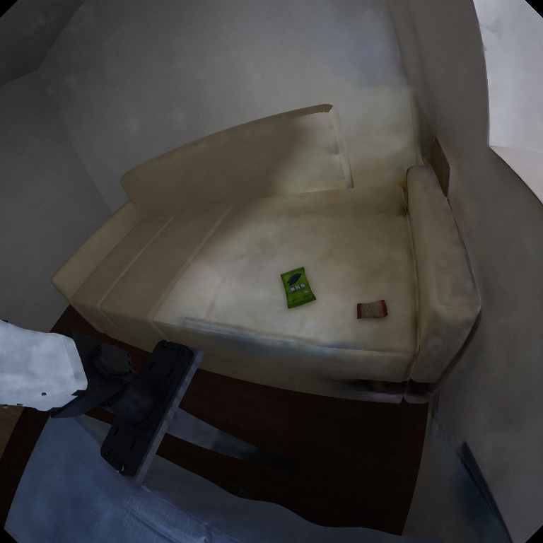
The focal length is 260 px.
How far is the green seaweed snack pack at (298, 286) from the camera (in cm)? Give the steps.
Actual size ≈ 7.1 cm
Endpoints: (285, 291), (308, 283)
Apparent size = sqrt((308 - 285)^2 + (291 - 283)^2) = 24 px
Distance from the camera = focal length * actual size / apparent size = 260 * 7.1 / 24 = 76.9 cm
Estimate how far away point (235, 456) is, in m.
0.425
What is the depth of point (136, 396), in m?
0.239
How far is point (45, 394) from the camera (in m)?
0.120
